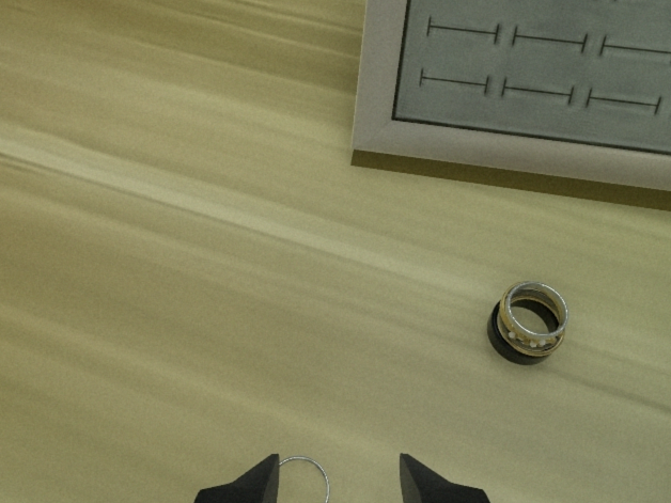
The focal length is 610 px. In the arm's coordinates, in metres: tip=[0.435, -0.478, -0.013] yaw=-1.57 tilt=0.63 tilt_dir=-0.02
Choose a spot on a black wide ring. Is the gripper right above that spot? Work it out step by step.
Black wide ring: pixel (499, 344)
Where the gripper would land: (335, 487)
Gap right in the image: about 0.054 m
Gap up in the image: about 0.042 m
Image right, in the arm's axes = (cos(yaw), sin(yaw)) = (cos(-1.57), sin(-1.57)) = (0.001, -1.000)
Image up, in the arm's axes = (-sin(yaw), cos(yaw)) = (1.000, 0.001)
Move = gap right * image right + gap up * image up = 0.054 * (0.001, -1.000) + 0.042 * (1.000, 0.001) = (0.042, -0.054) m
New position = tip + move = (0.435, -0.478) + (0.042, -0.054) = (0.477, -0.532) m
Length of the move = sqrt(0.042^2 + (-0.054)^2) = 0.068 m
Lined up (within 0.02 m)? 0.068 >= 0.02, so no
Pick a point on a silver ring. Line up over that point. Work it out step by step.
Silver ring: pixel (561, 299)
Where the gripper would land: (335, 487)
Gap right in the image: about 0.072 m
Gap up in the image: about 0.052 m
Image right, in the arm's axes = (cos(yaw), sin(yaw)) = (cos(-1.57), sin(-1.57)) = (0.001, -1.000)
Image up, in the arm's axes = (-sin(yaw), cos(yaw)) = (1.000, 0.001)
Move = gap right * image right + gap up * image up = 0.072 * (0.001, -1.000) + 0.052 * (1.000, 0.001) = (0.052, -0.072) m
New position = tip + move = (0.435, -0.478) + (0.052, -0.072) = (0.487, -0.550) m
Length of the move = sqrt(0.052^2 + (-0.072)^2) = 0.089 m
Lined up already (within 0.02 m)? 0.089 >= 0.02, so no
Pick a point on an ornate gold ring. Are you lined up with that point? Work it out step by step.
Ornate gold ring: pixel (531, 343)
Where the gripper would land: (335, 487)
Gap right in the image: about 0.061 m
Gap up in the image: about 0.039 m
Image right, in the arm's axes = (cos(yaw), sin(yaw)) = (cos(-1.57), sin(-1.57)) = (0.001, -1.000)
Image up, in the arm's axes = (-sin(yaw), cos(yaw)) = (1.000, 0.001)
Move = gap right * image right + gap up * image up = 0.061 * (0.001, -1.000) + 0.039 * (1.000, 0.001) = (0.039, -0.061) m
New position = tip + move = (0.435, -0.478) + (0.039, -0.061) = (0.474, -0.539) m
Length of the move = sqrt(0.039^2 + (-0.061)^2) = 0.072 m
Lined up (within 0.02 m)? 0.072 >= 0.02, so no
